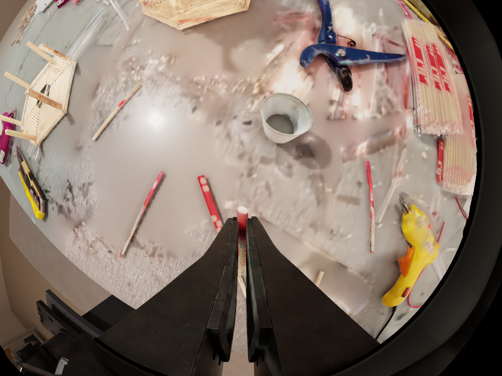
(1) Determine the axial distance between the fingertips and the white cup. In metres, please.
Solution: about 0.130 m
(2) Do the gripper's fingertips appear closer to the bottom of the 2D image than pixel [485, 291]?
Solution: no
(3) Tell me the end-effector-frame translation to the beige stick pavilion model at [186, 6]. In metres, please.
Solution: 0.087 m left, then 0.175 m up, then 0.251 m forward
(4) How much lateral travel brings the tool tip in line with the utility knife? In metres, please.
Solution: 0.399 m left
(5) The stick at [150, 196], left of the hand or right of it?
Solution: left
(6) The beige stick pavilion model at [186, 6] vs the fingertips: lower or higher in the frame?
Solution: higher
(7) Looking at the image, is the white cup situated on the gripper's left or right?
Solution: right
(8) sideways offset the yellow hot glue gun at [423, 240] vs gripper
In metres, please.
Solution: 0.238 m right
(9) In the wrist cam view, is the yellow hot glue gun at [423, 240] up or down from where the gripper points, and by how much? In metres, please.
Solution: 0.087 m down
